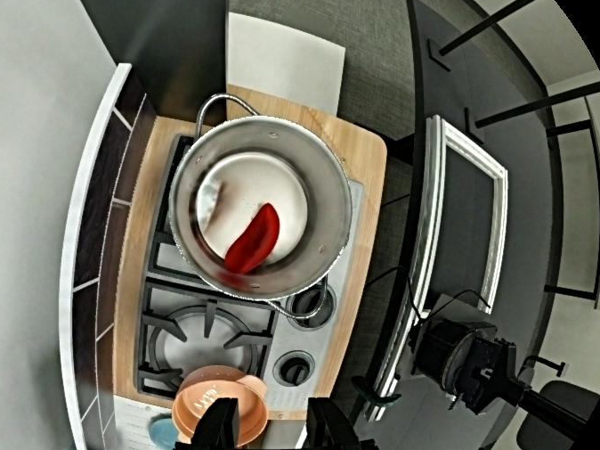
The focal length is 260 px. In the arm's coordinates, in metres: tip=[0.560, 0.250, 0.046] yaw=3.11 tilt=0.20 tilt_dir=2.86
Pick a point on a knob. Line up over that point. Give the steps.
Knob: at (295, 367)
Where the gripper would land: (249, 342)
Gap right in the picture ≈ 0.049 m
Gap up in the picture ≈ -0.038 m
Picture right, in the arm's axes = (cos(yaw), sin(yaw)) = (cos(3.11), sin(3.11)) = (-1.000, 0.032)
Picture up, in the arm's axes = (-sin(yaw), cos(yaw)) = (-0.032, -1.000)
Move = gap right · picture right + gap up · picture up = 0.049 · (-1.000, 0.032) + (-0.038) · (-0.032, -1.000) = (-0.048, 0.040) m
Target = tip + move = (0.560, 0.250) + (-0.048, 0.040) = (0.512, 0.290) m
Distance to move = √((-0.048)² + 0.040²) = 0.062 m
Lined up already (within 0.02 m)? 0.062 ≥ 0.02, so no
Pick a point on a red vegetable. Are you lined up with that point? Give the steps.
Red vegetable: at (261, 240)
Where the gripper would land: (249, 342)
Gap right in the picture ≈ 0.007 m
Gap up in the picture ≈ 0.101 m
Picture right, in the arm's axes = (cos(yaw), sin(yaw)) = (cos(3.11), sin(3.11)) = (-1.000, 0.032)
Picture up, in the arm's axes = (-sin(yaw), cos(yaw)) = (-0.032, -1.000)
Move = gap right · picture right + gap up · picture up = 0.007 · (-1.000, 0.032) + 0.101 · (-0.032, -1.000) = (-0.010, -0.101) m
Target = tip + move = (0.560, 0.250) + (-0.010, -0.101) = (0.550, 0.149) m
Distance to move = √((-0.010)² + (-0.101)²) = 0.101 m
Lined up (within 0.02 m)? 0.101 ≥ 0.02, so no
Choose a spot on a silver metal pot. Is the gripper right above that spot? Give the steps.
Silver metal pot: at (304, 207)
Where the gripper would land: (249, 342)
Gap right in the picture ≈ 0.051 m
Gap up in the picture ≈ 0.131 m
Picture right, in the arm's axes = (cos(yaw), sin(yaw)) = (cos(3.11), sin(3.11)) = (-1.000, 0.032)
Picture up, in the arm's axes = (-sin(yaw), cos(yaw)) = (-0.032, -1.000)
Move = gap right · picture right + gap up · picture up = 0.051 · (-1.000, 0.032) + 0.131 · (-0.032, -1.000) = (-0.055, -0.129) m
Target = tip + move = (0.560, 0.250) + (-0.055, -0.129) = (0.505, 0.121) m
Distance to move = √((-0.055)² + (-0.129)²) = 0.140 m
Lined up (within 0.02 m)? 0.140 ≥ 0.02, so no
